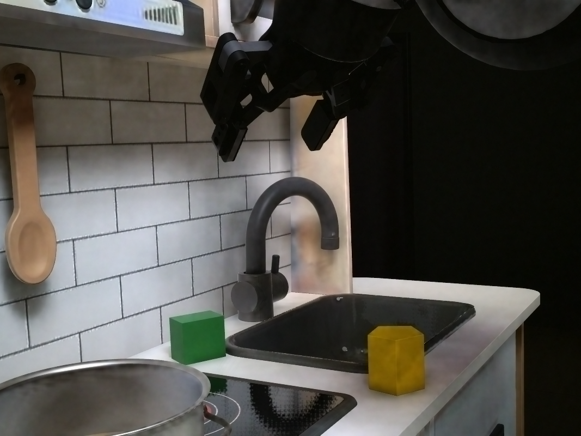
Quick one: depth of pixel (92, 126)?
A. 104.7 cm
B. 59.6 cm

B. 59.6 cm

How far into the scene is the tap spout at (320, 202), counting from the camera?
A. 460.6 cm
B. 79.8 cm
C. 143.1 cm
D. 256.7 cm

B. 79.8 cm

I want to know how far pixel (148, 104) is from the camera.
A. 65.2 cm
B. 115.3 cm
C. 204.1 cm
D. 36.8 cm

A. 65.2 cm

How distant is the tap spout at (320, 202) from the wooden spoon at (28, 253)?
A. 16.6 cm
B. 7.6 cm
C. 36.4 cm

C. 36.4 cm

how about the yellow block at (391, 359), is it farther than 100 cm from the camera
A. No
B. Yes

A. No

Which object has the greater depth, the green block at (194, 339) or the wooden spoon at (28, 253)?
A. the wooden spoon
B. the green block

B. the green block

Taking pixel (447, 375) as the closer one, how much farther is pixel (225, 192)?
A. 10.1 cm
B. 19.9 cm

B. 19.9 cm

